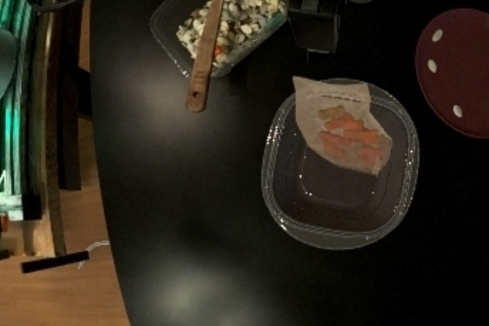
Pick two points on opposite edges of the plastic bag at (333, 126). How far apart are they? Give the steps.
Actual size ≈ 9.7 cm
Edge pixels: (297, 123), (383, 130)
Size in pixels = √((383 − 297)² + (130 − 123)²) = 86 px
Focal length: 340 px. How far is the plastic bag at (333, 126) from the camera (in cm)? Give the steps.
Distance from the camera = focal length × actual size ÷ size in pixels = 340 × 9.7 ÷ 86 = 38.3 cm
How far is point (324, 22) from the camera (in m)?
0.184
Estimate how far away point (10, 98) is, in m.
0.415
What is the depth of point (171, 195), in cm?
44.5
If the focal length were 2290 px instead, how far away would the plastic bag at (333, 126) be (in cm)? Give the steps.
Distance from the camera = focal length × actual size ÷ size in pixels = 2290 × 9.7 ÷ 86 = 258.3 cm
